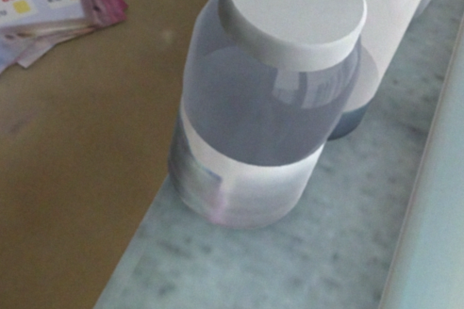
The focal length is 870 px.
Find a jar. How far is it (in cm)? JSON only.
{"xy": [256, 151], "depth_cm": 36.0}
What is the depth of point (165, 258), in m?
0.394
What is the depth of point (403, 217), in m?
0.437
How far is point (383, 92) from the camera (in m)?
0.491
